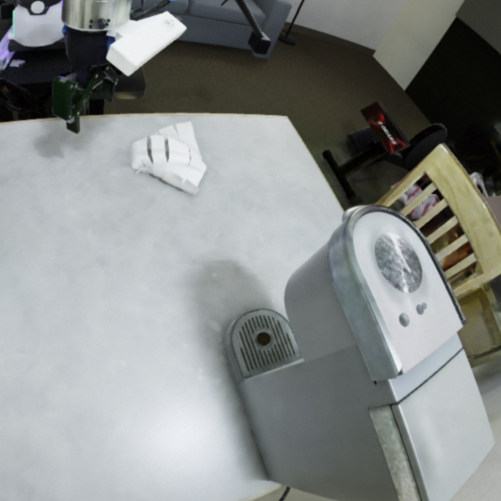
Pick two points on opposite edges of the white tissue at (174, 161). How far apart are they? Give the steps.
True size ≈ 11.9 cm
Endpoints: (144, 172), (200, 153)
Apparent size = √((200 − 144)² + (172 − 153)²) = 59 px
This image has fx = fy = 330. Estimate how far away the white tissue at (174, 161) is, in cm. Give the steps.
Depth = focal length × true size ÷ apparent size = 330 × 11.9 ÷ 59 = 66.6 cm
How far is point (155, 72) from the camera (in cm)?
210.7
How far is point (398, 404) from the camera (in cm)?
17.3
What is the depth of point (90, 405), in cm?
35.1
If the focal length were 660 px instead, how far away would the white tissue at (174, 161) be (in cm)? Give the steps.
Depth = focal length × true size ÷ apparent size = 660 × 11.9 ÷ 59 = 133.1 cm
